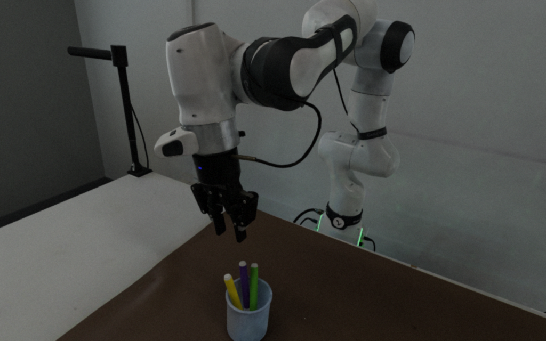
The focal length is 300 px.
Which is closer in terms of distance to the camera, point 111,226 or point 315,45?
point 315,45

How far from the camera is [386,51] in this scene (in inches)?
26.07

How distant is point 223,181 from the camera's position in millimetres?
475

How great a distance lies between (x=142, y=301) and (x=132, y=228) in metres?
0.29

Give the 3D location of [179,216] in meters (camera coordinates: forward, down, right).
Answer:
(0.963, 0.148, -0.300)

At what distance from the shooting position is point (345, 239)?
3.281ft

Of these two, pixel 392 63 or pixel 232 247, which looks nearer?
pixel 392 63

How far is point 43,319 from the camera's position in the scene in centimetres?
60.6

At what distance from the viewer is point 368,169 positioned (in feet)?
2.85

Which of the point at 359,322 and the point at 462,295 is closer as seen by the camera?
the point at 359,322

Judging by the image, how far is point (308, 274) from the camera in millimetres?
775

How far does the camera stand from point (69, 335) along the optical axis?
0.58 m

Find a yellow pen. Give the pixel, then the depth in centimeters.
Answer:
(237,304), 58.5 centimeters

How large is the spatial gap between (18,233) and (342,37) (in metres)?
0.97

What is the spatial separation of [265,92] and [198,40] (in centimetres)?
10.9

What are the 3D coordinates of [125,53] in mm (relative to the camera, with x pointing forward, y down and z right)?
(1002, -394, -496)

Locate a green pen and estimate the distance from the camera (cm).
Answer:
(253, 282), 60.7 cm

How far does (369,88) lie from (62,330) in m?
0.88

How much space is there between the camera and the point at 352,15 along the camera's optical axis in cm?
56.7
